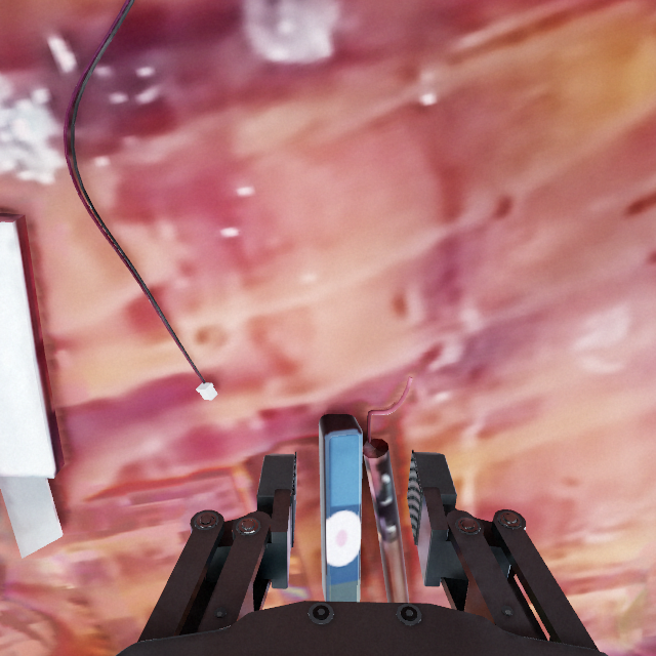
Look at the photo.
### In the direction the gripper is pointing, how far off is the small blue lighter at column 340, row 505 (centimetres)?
1.7 centimetres

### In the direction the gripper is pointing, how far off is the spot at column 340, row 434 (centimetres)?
1.8 centimetres

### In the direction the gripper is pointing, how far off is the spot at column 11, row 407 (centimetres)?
2.2 centimetres

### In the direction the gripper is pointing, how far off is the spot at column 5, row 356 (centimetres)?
2.2 centimetres

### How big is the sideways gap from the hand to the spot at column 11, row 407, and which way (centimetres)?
left: 10.3 centimetres

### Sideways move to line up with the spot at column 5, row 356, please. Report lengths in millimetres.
left: 100 millimetres

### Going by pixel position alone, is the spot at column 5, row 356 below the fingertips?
no

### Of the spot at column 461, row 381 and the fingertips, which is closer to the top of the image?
the spot at column 461, row 381

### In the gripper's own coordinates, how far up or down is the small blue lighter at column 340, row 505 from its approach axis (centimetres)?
down: 2.8 centimetres

